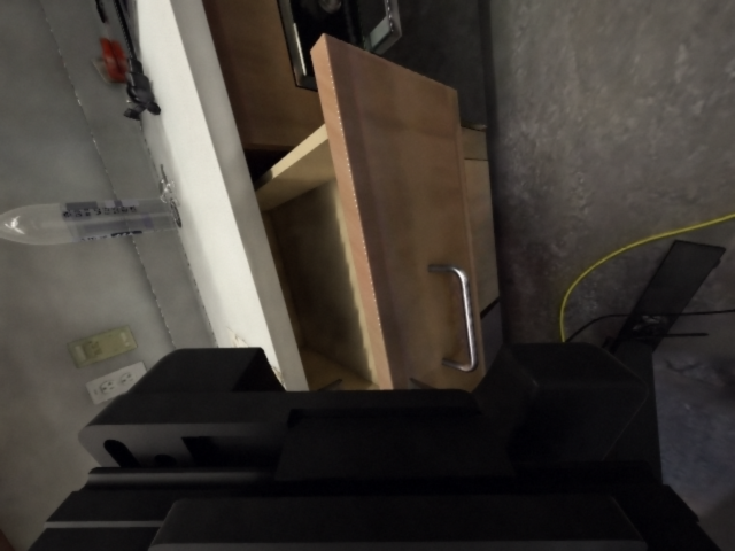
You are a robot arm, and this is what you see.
Operator: Estimate the extra distance from the camera to the surface at (43,49) compared with the clear water bottle at pixel (77,220).
A: 0.086 m
B: 0.836 m
C: 0.184 m
D: 0.392 m
Robot: A
Operator: quick q: the surface at (6,481) farther from cam than the surface at (202,91)?
A: Yes
B: No
Robot: A
Operator: I'd like the distance from the camera to the surface at (386,341).
A: 0.122 m
B: 0.195 m
Robot: B
Operator: I'd like to know the distance between the surface at (202,91) and the clear water bottle at pixel (77,220).
A: 0.305 m
B: 0.470 m
Robot: B
Operator: Distance from the surface at (386,341) to the surface at (43,49)?
A: 1.035 m
B: 0.474 m
Robot: A
Operator: Does the surface at (229,195) sit beyond the 0.4 m mark from the camera?
A: No
B: Yes
Robot: A
